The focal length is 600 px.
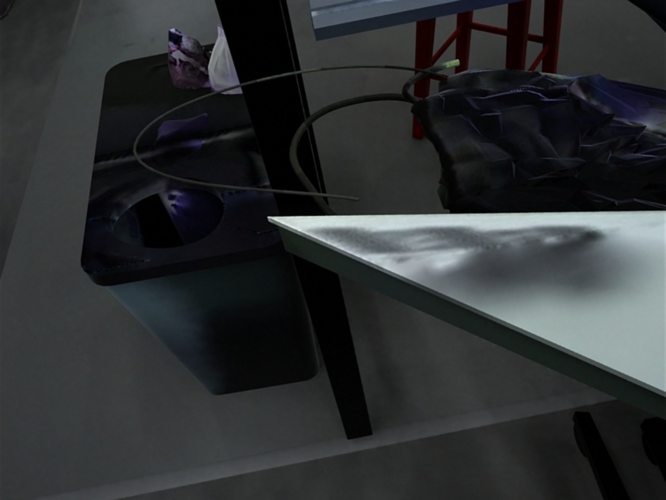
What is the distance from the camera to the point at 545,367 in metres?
1.206

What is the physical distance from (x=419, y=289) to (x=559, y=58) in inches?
70.82

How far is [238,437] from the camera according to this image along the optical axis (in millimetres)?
1202

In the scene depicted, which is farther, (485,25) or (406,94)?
(485,25)

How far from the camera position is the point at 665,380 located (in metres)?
0.198

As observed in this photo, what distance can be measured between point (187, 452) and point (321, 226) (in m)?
1.060

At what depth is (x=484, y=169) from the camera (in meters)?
0.276

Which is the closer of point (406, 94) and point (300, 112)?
point (406, 94)

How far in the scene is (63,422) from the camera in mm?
1277

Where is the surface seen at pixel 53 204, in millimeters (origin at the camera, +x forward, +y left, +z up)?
(1717, 797, 130)

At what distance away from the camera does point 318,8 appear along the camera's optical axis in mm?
396

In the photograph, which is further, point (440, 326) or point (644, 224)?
point (440, 326)

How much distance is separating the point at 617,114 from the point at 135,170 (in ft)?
2.661

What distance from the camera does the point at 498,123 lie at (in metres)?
0.299

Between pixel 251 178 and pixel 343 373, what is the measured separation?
33.5 centimetres

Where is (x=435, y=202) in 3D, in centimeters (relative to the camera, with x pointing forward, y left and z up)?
(152.2, -25.8, 12.0)

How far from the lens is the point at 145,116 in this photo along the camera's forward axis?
1.064 meters
